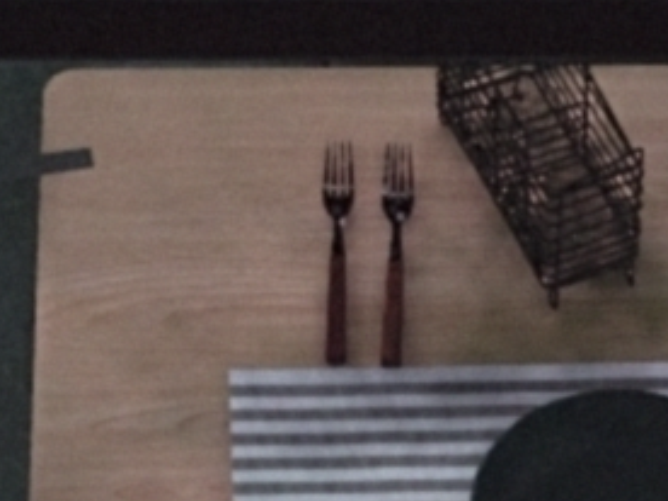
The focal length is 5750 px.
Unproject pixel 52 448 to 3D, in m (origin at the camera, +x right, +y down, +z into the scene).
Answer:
(-0.203, 0.143, 4.141)

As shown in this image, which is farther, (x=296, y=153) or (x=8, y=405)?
(x=8, y=405)

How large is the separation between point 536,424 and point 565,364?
85 mm

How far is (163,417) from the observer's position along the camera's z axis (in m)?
4.16

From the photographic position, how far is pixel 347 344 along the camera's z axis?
165.51 inches

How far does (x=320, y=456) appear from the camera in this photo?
4133 millimetres

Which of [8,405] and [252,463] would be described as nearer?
[252,463]

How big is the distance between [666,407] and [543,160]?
0.903 feet

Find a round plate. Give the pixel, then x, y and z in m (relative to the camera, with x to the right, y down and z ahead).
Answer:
[647, 465], at (0.225, 0.154, 4.117)

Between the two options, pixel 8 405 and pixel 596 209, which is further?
pixel 8 405

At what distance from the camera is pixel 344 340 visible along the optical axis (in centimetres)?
419.3

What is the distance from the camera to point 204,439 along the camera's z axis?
4147mm

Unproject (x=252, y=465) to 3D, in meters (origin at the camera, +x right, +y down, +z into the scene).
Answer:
(-0.058, 0.155, 4.128)

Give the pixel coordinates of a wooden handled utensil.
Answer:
(393, 289)

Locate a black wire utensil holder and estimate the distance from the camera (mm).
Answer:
(536,267), 4209 mm

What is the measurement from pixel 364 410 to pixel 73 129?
1.152ft

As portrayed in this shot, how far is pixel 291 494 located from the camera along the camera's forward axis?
13.485 feet

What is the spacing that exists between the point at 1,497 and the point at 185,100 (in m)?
0.64

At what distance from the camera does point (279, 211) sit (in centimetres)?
428.8

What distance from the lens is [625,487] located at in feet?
13.47
